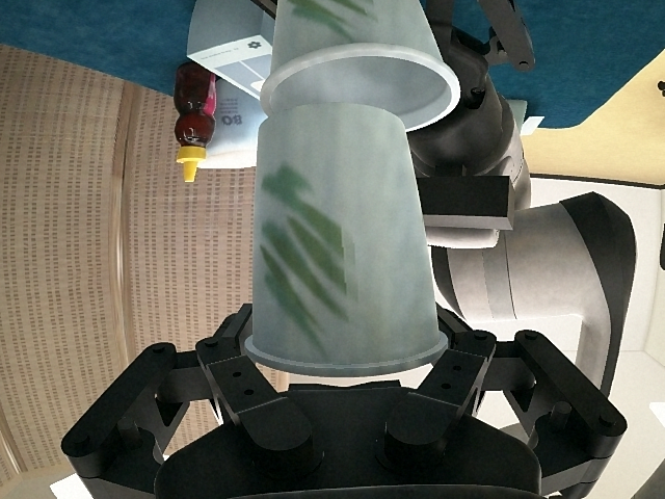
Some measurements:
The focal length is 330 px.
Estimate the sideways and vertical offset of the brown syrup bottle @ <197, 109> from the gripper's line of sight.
0.173m to the left, then 0.156m up

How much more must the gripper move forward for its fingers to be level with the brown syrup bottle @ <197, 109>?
About 0.261m

